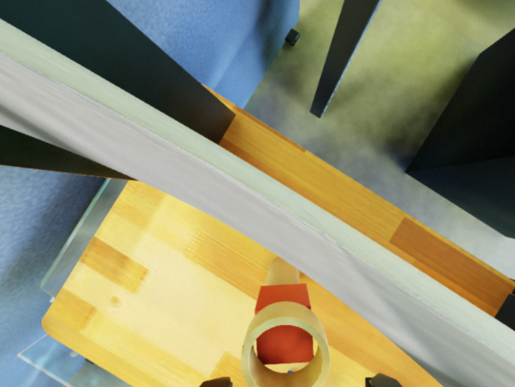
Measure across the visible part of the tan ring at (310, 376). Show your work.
Physical size ≈ 4.0 cm
Opposite edges: (241, 353), (329, 353)
Size in pixels = 329 - 241 = 88 px
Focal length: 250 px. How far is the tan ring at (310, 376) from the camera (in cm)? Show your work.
Distance = focal length × physical size / size in pixels = 250 × 4.0 / 88 = 11.4 cm
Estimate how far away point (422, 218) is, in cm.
78.8
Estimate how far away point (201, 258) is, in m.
0.24
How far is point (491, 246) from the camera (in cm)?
79.1
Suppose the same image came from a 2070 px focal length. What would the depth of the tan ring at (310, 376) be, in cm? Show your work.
Distance = focal length × physical size / size in pixels = 2070 × 4.0 / 88 = 94.1 cm
